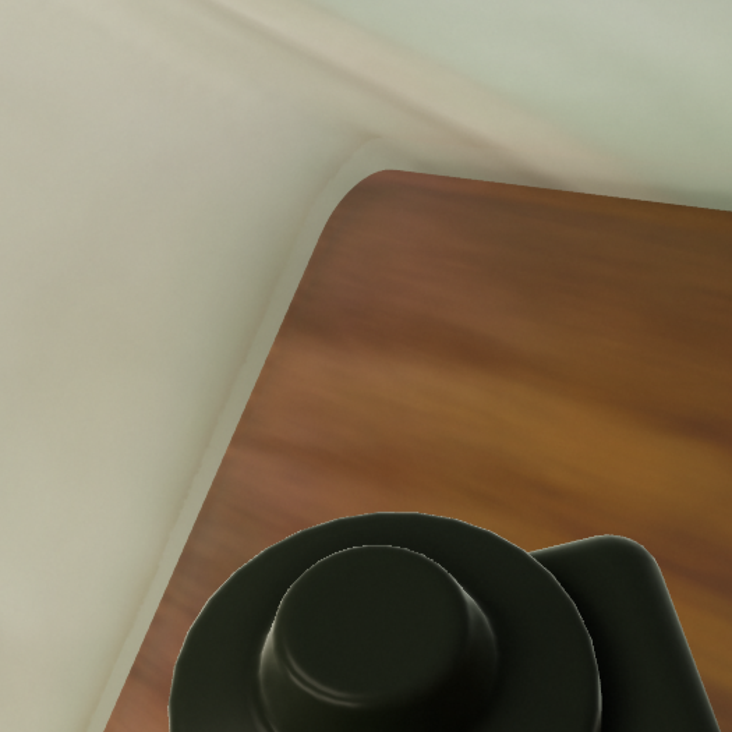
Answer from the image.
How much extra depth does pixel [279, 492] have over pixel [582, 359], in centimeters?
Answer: about 7.7 cm
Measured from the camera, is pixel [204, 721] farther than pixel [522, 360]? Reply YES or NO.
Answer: NO
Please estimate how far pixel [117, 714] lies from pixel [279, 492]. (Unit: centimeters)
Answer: about 8.3 cm
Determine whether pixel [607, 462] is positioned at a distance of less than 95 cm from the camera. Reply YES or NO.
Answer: YES
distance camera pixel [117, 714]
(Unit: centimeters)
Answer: about 57.2 cm
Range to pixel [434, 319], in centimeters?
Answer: about 52.6 cm
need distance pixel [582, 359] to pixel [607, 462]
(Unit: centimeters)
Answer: about 3.1 cm
